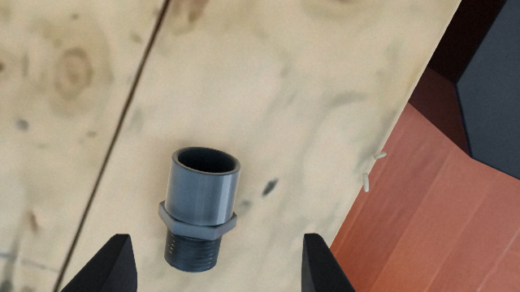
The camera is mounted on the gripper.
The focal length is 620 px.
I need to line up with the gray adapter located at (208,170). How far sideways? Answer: left by 1.2 centimetres
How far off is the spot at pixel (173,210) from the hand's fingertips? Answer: 10.0 centimetres
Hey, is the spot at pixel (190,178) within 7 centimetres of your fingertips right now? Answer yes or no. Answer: no
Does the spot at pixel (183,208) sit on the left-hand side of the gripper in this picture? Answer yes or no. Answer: yes
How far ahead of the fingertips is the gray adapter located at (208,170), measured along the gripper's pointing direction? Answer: 9.8 centimetres
